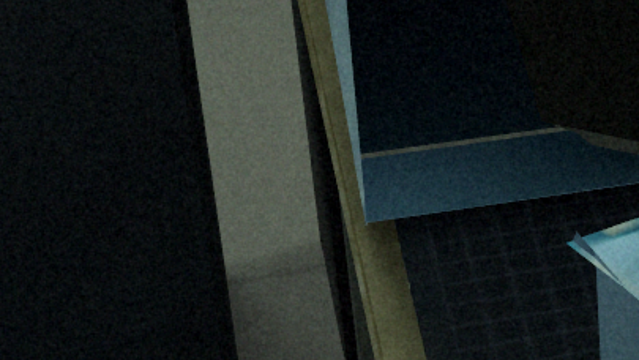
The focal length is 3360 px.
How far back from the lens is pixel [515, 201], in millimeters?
Approximately 1004 mm
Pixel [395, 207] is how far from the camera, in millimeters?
Approximately 1000 mm
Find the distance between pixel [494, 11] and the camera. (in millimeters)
Approximately 1083 mm
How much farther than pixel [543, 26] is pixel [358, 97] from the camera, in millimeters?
Approximately 464 mm
